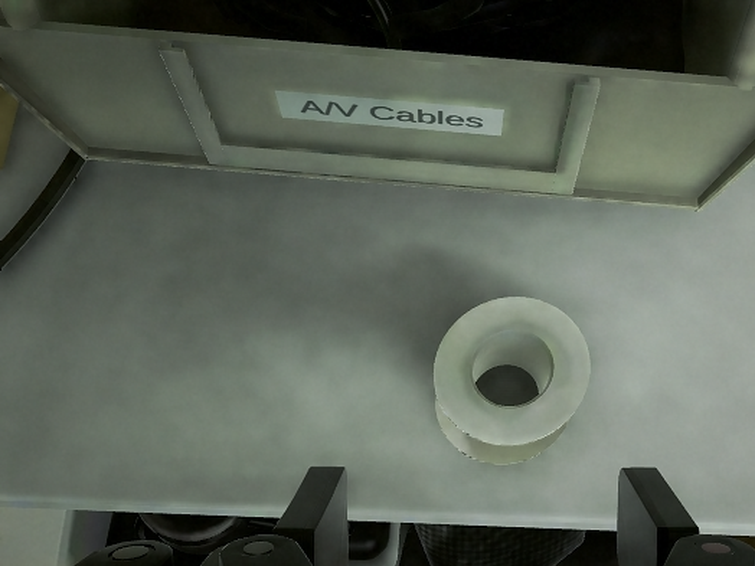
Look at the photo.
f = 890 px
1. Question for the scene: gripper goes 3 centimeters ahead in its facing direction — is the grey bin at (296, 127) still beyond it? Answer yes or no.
yes
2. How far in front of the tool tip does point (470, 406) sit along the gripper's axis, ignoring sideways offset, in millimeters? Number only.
53
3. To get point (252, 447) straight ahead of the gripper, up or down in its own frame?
down
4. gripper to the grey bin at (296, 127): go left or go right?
left
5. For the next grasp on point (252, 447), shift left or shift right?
left
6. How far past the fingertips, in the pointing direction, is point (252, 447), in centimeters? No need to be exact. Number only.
8
